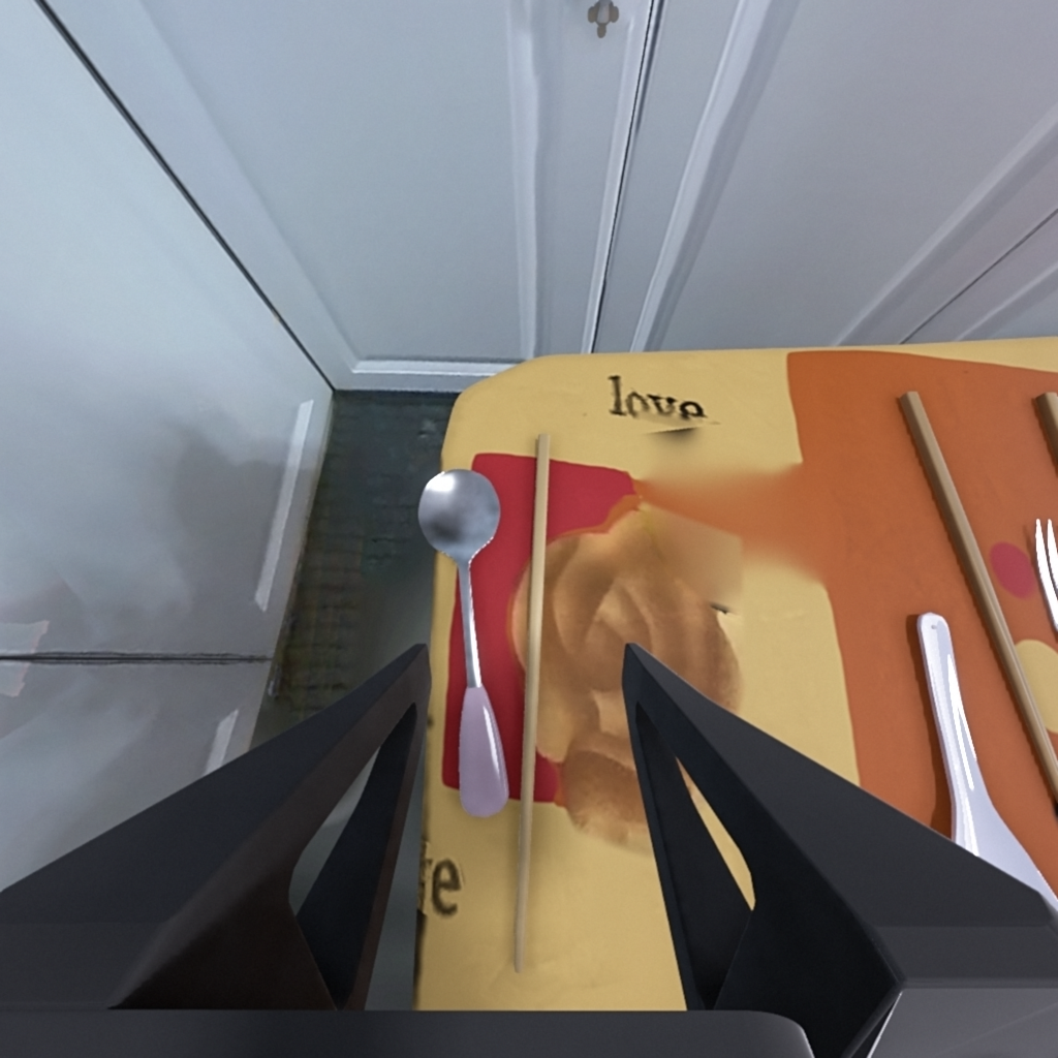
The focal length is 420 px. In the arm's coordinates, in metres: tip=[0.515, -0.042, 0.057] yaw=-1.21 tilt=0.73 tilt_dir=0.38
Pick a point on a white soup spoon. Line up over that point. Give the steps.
White soup spoon: pixel (994, 837)
Where the gripper would land: (531, 661)
Gap right in the image ≈ 0.186 m
Gap up in the image ≈ -0.068 m
Image right, in the arm's axes = (cos(yaw), sin(yaw)) = (cos(-1.21), sin(-1.21)) = (0.353, -0.936)
Image up, in the arm's axes = (-sin(yaw), cos(yaw)) = (0.936, 0.353)
Move = gap right × image right + gap up × image up = 0.186 × (0.353, -0.936) + (-0.068) × (0.936, 0.353) = (0.002, -0.198) m
Goal = tip + move = (0.515, -0.042) + (0.002, -0.198) = (0.517, -0.240) m
Length of the move = √(0.002² + (-0.198)²) = 0.198 m
Lined up before moving (within 0.02 m)? 0.198 ≥ 0.02, so no
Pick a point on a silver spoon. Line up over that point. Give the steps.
Silver spoon: pixel (473, 502)
Where the gripper would land: (531, 661)
Gap right in the image ≈ -0.030 m
Gap up in the image ≈ 0.081 m
Image right, in the arm's axes = (cos(yaw), sin(yaw)) = (cos(-1.21), sin(-1.21)) = (0.353, -0.936)
Image up, in the arm's axes = (-sin(yaw), cos(yaw)) = (0.936, 0.353)
Move = gap right × image right + gap up × image up = -0.030 × (0.353, -0.936) + 0.081 × (0.936, 0.353) = (0.065, 0.057) m
Goal = tip + move = (0.515, -0.042) + (0.065, 0.057) = (0.580, 0.015) m
Length of the move = √(0.065² + 0.057²) = 0.086 m
Lined up before moving (within 0.02 m)? 0.086 ≥ 0.02, so no
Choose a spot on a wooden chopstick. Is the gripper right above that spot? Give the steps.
Wooden chopstick: pixel (918, 414)
Where the gripper would land: (531, 661)
Gap right in the image ≈ 0.209 m
Gap up in the image ≈ 0.125 m
Image right, in the arm's axes = (cos(yaw), sin(yaw)) = (cos(-1.21), sin(-1.21)) = (0.353, -0.936)
Image up, in the arm's axes = (-sin(yaw), cos(yaw)) = (0.936, 0.353)
Move = gap right × image right + gap up × image up = 0.209 × (0.353, -0.936) + 0.125 × (0.936, 0.353) = (0.191, -0.151) m
Goal = tip + move = (0.515, -0.042) + (0.191, -0.151) = (0.706, -0.193) m
Length of the move = √(0.191² + (-0.151)²) = 0.243 m
Lined up (within 0.02 m)? 0.243 ≥ 0.02, so no
